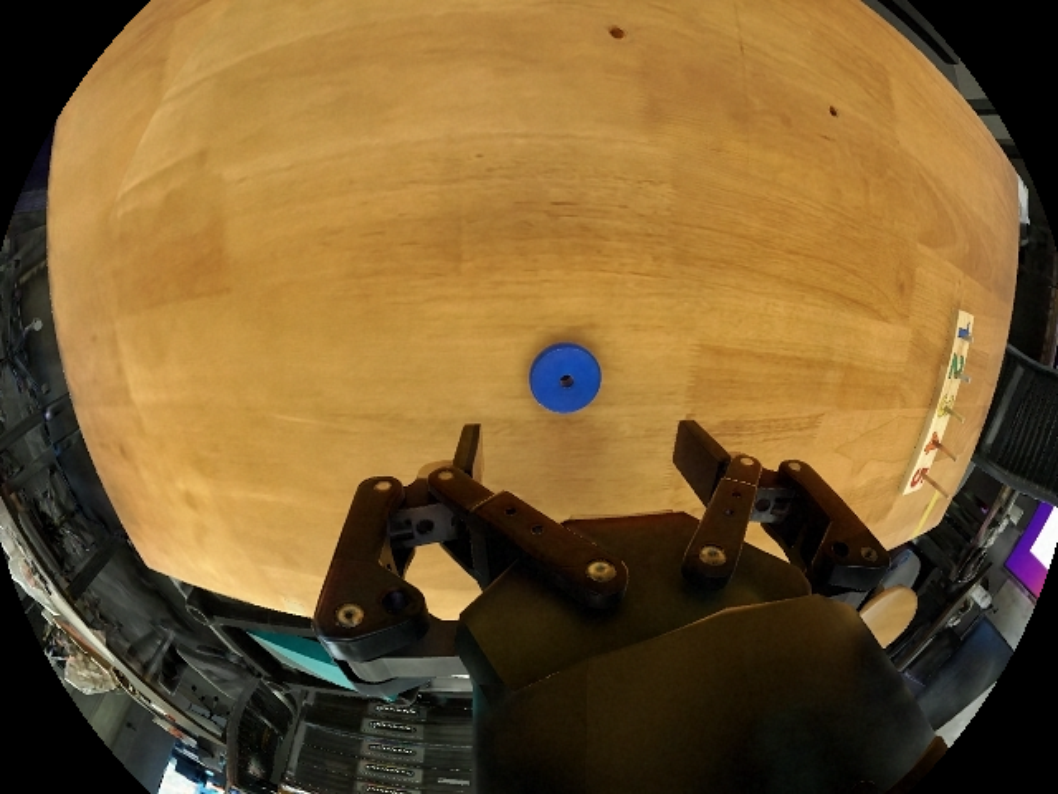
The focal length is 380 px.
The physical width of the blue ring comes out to 3.8 centimetres.
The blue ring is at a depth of 19.3 centimetres.
